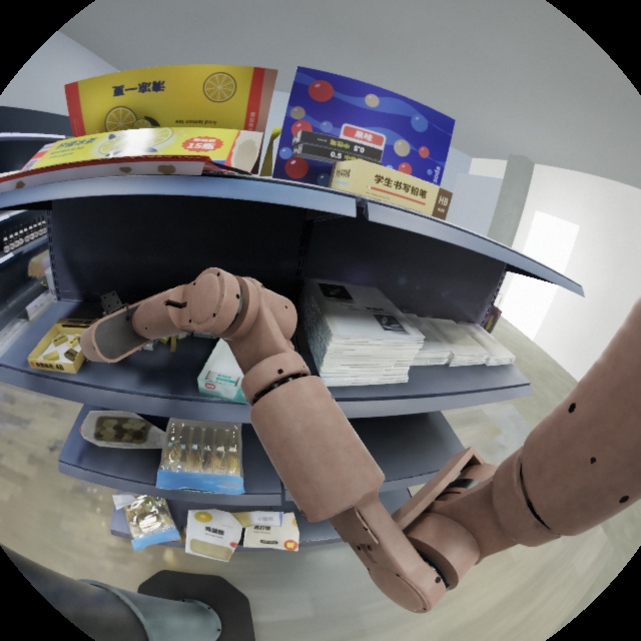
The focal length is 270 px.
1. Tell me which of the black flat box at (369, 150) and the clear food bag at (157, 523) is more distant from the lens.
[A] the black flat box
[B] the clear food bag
B
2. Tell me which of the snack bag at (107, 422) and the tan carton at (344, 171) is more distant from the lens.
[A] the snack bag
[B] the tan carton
A
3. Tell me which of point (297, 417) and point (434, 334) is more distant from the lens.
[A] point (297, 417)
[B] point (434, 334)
B
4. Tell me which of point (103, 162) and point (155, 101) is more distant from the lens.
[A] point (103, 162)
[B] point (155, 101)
B
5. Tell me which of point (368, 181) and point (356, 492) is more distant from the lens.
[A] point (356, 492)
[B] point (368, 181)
B
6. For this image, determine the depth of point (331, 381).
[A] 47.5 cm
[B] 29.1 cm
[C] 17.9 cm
A
